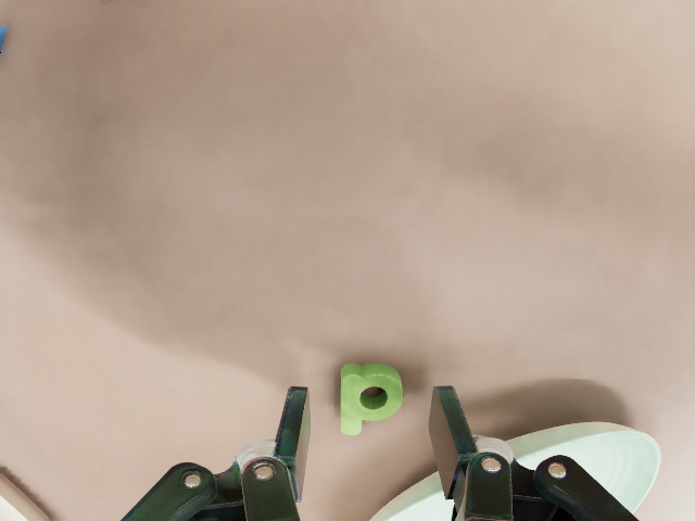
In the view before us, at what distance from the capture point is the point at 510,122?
106 millimetres

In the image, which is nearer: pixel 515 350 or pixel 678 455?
pixel 515 350

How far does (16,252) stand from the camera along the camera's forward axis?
121 millimetres

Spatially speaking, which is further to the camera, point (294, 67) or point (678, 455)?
point (678, 455)

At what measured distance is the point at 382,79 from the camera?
10.3 cm

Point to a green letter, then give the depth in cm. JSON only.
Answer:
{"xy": [351, 391], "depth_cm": 12.9}

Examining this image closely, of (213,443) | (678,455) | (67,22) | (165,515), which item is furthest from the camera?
(678,455)

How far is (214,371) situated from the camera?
0.449 feet

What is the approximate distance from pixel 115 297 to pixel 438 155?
136 millimetres

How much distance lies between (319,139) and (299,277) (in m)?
0.047

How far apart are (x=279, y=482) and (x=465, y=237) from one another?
95 millimetres

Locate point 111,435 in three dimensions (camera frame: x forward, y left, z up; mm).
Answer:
(154, 133, -99)

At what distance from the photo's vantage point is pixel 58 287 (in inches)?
4.96

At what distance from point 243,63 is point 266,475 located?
0.397 feet

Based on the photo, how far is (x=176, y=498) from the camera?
0.216 ft

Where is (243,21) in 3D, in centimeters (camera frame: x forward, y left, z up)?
(9.6, 3.4, 7.9)

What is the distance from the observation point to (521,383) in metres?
0.139

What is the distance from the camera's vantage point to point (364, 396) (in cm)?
13.8
